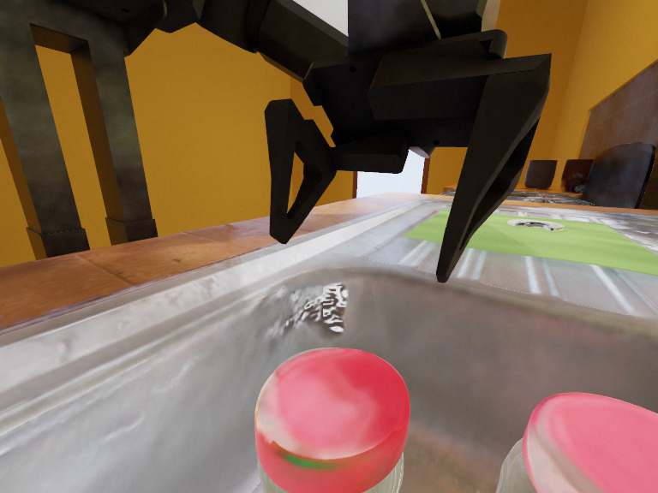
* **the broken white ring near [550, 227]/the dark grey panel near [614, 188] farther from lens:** The dark grey panel.
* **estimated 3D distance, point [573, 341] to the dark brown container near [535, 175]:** 57 inches.
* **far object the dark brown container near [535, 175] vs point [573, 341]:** The dark brown container near [535, 175].
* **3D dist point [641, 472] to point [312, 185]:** 8 inches.
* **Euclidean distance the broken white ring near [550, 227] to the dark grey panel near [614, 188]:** 24 inches.
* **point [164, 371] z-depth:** 6 inches.
